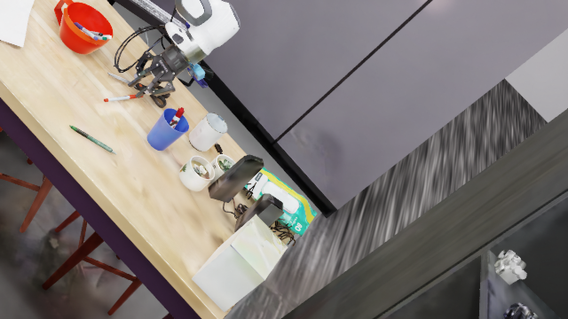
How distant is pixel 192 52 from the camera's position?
1.963 m

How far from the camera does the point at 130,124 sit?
1.948 meters

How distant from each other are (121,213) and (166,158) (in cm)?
28.0

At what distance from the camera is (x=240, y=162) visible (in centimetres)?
192.5

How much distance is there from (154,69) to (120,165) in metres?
0.320

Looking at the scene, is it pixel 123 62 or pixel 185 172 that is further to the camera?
pixel 123 62

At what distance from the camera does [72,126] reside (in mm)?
1781

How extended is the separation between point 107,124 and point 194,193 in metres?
0.288

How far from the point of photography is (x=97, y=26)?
204.0 cm

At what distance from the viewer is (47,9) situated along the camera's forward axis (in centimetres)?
201.3

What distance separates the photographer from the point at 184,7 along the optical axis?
1.943 m

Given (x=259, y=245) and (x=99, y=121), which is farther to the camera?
(x=99, y=121)

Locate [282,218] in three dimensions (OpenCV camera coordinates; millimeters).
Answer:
(-4, 169, 2111)

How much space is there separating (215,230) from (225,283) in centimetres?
22.9

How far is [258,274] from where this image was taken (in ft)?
5.487

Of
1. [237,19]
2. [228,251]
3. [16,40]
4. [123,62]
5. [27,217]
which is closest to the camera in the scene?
[228,251]

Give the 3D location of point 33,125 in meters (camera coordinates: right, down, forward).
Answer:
(-0.590, -0.080, 1.735)

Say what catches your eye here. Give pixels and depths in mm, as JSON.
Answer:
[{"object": "white box", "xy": [249, 243], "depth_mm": 1717}, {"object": "wooden stool", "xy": [70, 262], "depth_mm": 2584}, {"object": "black speaker", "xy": [221, 190], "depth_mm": 1974}, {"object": "white mug", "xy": [199, 134], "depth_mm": 2044}, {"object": "white plant pot", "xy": [201, 174], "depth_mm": 1948}, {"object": "blue cup", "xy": [163, 136], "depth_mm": 1919}]
